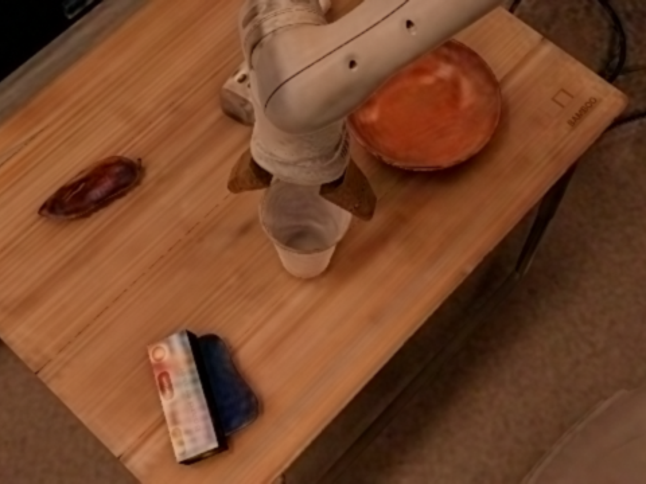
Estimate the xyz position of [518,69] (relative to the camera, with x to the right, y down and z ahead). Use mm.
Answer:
(268, -237, 1347)

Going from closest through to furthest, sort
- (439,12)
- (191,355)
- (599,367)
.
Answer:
1. (439,12)
2. (191,355)
3. (599,367)

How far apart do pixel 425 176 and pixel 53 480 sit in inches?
30.69

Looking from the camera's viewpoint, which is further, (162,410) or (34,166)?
(34,166)

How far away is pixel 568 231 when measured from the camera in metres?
1.74

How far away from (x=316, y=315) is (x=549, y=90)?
45.3 centimetres

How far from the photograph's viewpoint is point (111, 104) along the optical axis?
1.31 meters

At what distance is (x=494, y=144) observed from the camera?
1.30 metres

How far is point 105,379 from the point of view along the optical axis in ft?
3.79

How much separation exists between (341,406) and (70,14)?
69.5 cm

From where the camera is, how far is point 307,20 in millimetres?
803

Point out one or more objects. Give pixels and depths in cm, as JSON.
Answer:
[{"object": "dark vegetable", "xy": [119, 170], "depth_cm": 122.8}]

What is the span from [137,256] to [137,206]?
0.231 feet

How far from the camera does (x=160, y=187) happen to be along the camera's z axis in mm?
1262

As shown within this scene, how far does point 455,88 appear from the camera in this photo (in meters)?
1.32

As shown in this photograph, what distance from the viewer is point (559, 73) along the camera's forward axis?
134.5cm

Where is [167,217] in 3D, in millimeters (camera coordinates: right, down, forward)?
(-200, -32, 1245)

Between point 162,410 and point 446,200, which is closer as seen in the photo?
point 162,410
